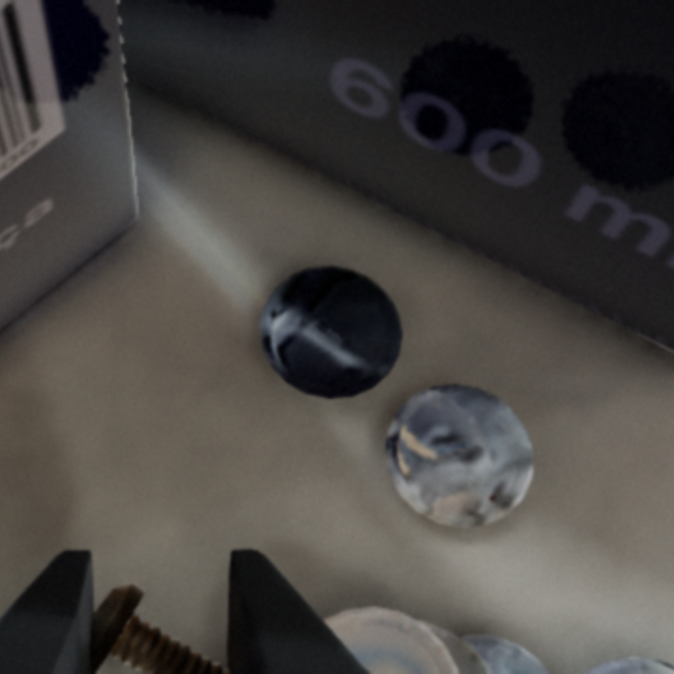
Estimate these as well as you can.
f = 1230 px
[request] Measure the width of the glossy black disc @ (337, 307) from the image. Answer in millimeters.
[reply] Roughly 20 mm.
[request] Could you estimate how far the glossy black disc @ (337, 307) is from the camera (millimeters)?
[reply] Roughly 179 mm.
